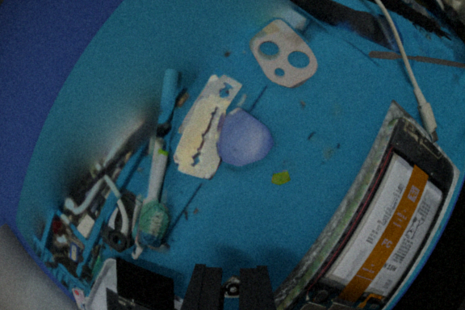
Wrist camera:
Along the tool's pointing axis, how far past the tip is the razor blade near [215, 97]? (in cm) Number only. 5.4
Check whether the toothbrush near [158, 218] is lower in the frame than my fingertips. No.
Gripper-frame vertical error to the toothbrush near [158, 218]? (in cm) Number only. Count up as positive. 2.2
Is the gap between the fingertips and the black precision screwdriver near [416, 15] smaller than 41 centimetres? Yes.
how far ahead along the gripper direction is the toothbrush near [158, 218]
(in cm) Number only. 2.2
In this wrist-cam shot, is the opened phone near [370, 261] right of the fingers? Yes.
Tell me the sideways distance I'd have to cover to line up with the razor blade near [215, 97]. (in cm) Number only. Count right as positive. -0.9
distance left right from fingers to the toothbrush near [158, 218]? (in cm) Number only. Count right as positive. -3.8
